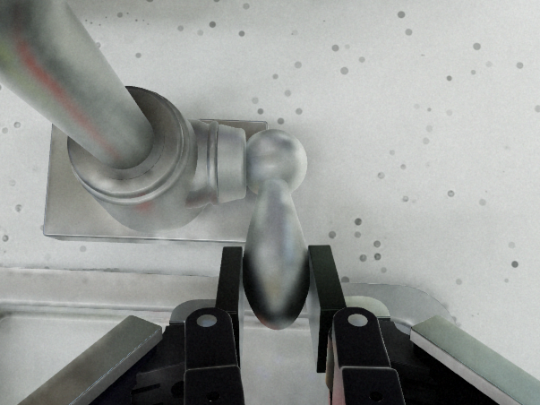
the tap lever located at (276, 223) depth from viewpoint ... 16.8 cm
point (334, 77) depth from viewpoint ... 24.5 cm
point (244, 149) depth from viewpoint ... 18.8 cm
point (384, 276) depth from viewpoint ... 23.2 cm
point (395, 49) depth from viewpoint ... 24.7 cm
